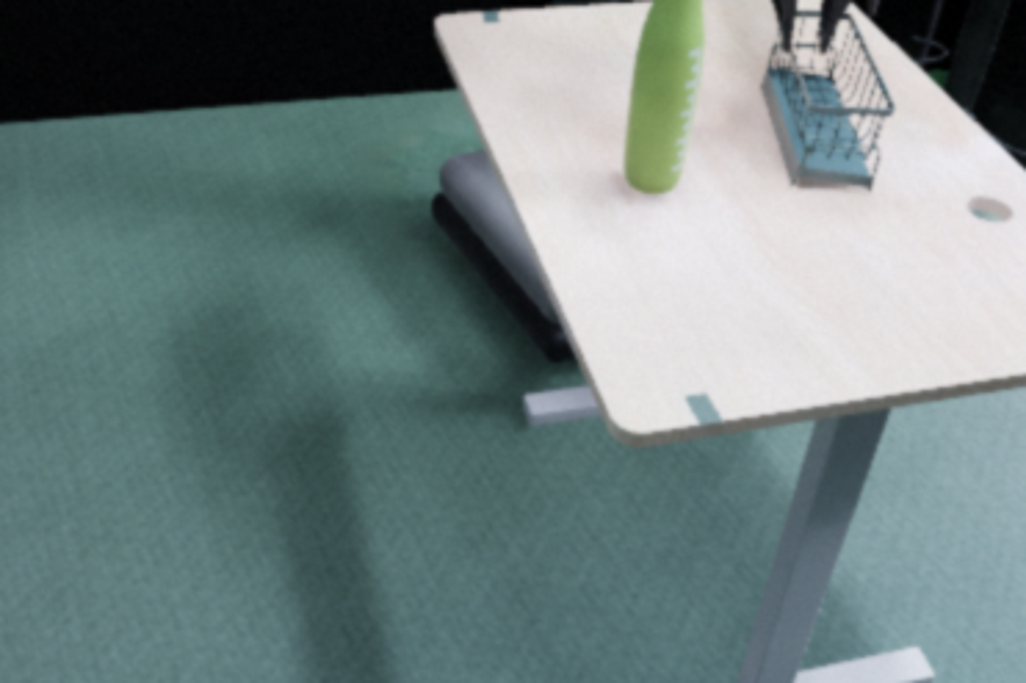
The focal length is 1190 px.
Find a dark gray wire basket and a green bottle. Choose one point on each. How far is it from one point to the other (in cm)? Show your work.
Dark gray wire basket: at (825, 136), depth ≈ 137.2 cm
Green bottle: at (648, 161), depth ≈ 125.4 cm
Offset in the image plane ≈ 22.0 cm
Depth offset = 137.2 - 125.4 = 11.8 cm
Straight-line distance = √(offset in the image plane² + depth offset²) = √(22.0² + 11.8²) = 25.0 cm
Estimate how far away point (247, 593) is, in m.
1.686
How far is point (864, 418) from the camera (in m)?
1.215
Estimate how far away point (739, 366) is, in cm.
108.7
